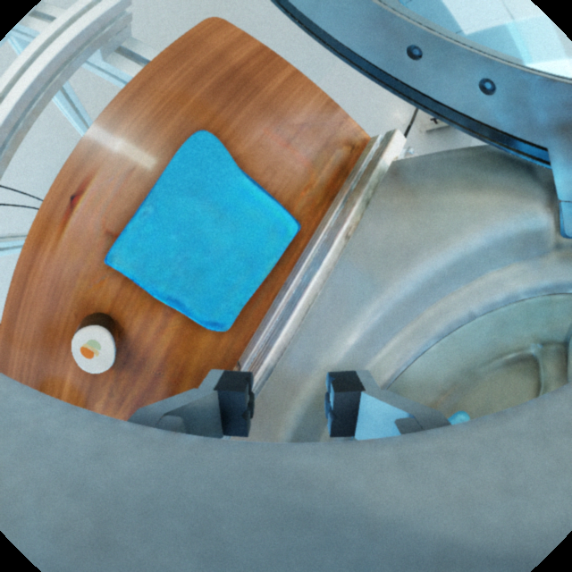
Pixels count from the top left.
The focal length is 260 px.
Between the surface at (209,391) and the surface at (88,403), which is at greater depth? Answer in a sentence.
It would be the surface at (88,403).
How distant is the blue folded cloth at (195,234) from the surface at (209,391)? Tell me briefly.
12.9 cm
How far off is the surface at (214,237) from the surface at (64,273)? Answer in a sentence.
It comes to 11.9 cm.
I'd like the distance from the camera to the blue folded cloth at (195,234). Answer in a sentence.
The blue folded cloth at (195,234) sits about 17.2 cm away.
What is the direct line distance between the surface at (485,299) and the surface at (126,74)? Tell me briefly.
Just about 30.7 cm.
